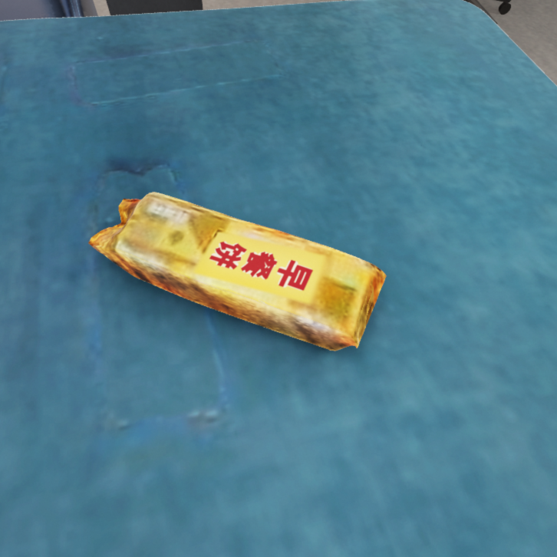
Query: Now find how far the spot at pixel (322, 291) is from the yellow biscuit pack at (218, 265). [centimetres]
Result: Roughly 7.0 cm in a straight line.
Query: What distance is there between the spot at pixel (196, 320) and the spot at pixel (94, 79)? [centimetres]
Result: Somewhere around 30.8 cm.
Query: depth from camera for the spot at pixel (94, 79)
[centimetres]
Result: It's about 39.8 cm away.
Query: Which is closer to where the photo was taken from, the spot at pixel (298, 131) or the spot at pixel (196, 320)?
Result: The spot at pixel (196, 320) is nearer the lens.
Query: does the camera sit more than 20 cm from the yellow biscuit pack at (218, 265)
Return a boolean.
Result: True
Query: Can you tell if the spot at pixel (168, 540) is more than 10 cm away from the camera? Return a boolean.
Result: True
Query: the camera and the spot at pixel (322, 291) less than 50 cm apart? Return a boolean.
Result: True
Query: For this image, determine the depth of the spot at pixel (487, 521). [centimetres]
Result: 21.5 cm, roughly.
